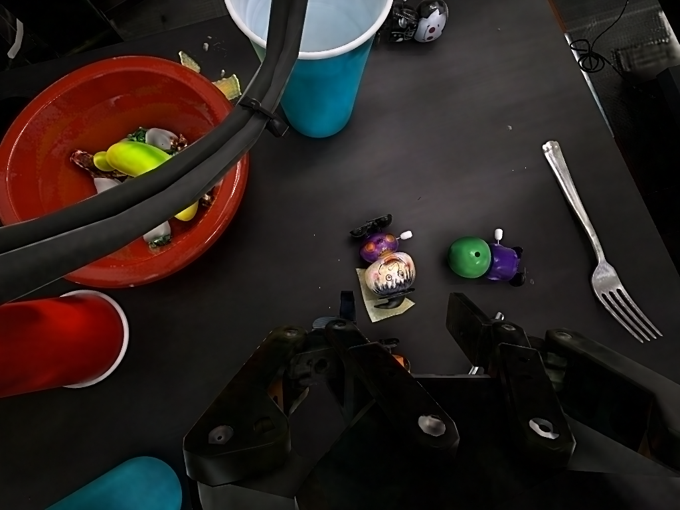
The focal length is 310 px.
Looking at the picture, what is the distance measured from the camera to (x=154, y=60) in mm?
233

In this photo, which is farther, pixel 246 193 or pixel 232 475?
pixel 246 193

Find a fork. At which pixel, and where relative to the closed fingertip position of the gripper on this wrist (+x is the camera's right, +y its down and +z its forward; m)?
[607,278], offset (0.200, -0.007, 0.095)

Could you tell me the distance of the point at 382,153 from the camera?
0.919 feet

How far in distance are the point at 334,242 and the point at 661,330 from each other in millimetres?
293

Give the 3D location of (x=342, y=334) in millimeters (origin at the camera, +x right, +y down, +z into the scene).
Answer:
(1, 29, 114)

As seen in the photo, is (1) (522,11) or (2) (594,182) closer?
(2) (594,182)

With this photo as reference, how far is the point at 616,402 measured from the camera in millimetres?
97

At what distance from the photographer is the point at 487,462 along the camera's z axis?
2.62 inches

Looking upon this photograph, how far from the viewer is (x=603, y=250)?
27.3cm

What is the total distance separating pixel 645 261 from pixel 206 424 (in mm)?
365

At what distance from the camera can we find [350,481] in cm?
6.3

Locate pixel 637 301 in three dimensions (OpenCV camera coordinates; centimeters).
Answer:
(26.0, 4.0, 26.7)

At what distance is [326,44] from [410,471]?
0.291 m

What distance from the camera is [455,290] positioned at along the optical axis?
0.265 metres

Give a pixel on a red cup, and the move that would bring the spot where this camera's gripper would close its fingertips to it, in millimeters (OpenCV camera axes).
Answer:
(85, 350), offset (-214, 40, 46)

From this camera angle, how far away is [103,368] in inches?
9.43

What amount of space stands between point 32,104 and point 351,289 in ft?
0.921

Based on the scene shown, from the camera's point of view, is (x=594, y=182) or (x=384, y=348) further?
(x=594, y=182)
